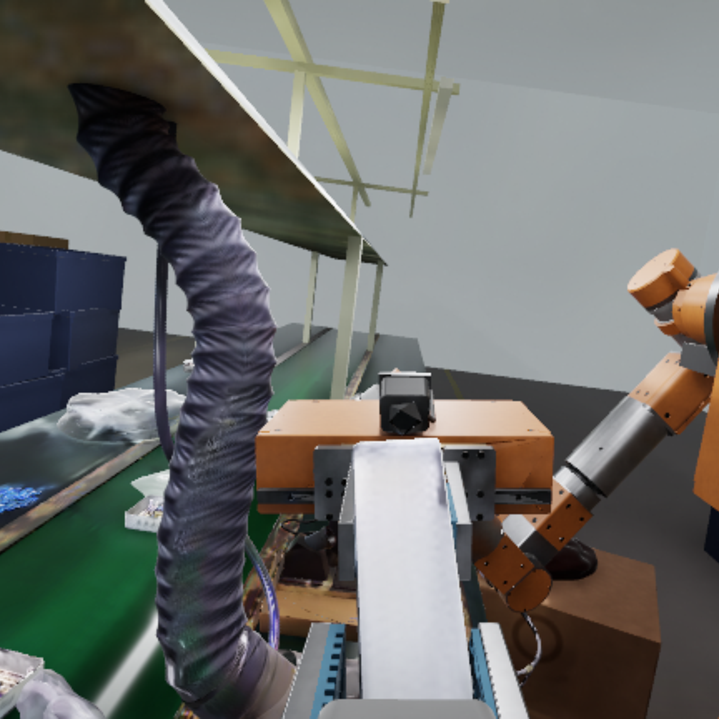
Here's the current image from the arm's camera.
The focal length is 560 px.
Prompt: Left of the end effector or right of it, where's the ribbed fume hose located at x=217, y=528?
Response: left

Prompt: fingertips to the ribbed fume hose located at x=217, y=528, forward component along the gripper's axis only? Report lengths in meters.
Response: 0.283

